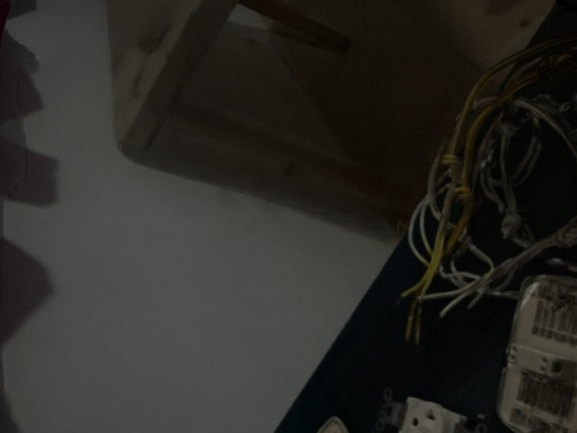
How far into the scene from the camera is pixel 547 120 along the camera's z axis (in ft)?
1.65

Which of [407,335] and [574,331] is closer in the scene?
[574,331]

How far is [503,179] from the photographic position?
535 millimetres

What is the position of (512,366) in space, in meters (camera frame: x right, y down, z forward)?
(0.155, 0.104, 0.498)

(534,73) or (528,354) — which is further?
(534,73)

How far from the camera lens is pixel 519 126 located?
540 millimetres

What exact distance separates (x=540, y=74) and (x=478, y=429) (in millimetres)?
255

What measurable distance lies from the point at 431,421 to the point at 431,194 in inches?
7.44

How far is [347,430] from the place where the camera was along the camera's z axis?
63.3 cm

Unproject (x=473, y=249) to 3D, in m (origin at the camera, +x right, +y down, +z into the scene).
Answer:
(0.144, 0.025, 0.560)

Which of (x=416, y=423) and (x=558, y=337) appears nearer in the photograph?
(x=558, y=337)

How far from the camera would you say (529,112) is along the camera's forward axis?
21.65 inches

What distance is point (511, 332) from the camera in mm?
507

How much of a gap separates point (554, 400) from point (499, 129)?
0.22m

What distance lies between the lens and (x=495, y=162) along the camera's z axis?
0.57 metres

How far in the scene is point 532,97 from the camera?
538mm

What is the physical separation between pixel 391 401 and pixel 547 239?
7.16 inches
